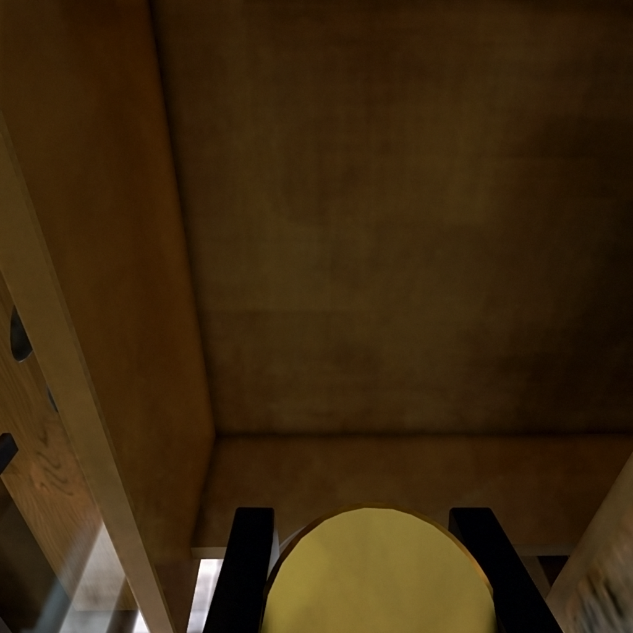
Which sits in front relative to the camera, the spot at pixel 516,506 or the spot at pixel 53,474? spot at pixel 516,506
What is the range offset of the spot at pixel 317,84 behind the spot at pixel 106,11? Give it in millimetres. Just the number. 55
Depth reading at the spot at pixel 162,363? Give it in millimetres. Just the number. 198
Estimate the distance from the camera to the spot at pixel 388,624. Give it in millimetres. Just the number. 60
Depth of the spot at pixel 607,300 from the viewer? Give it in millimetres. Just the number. 260
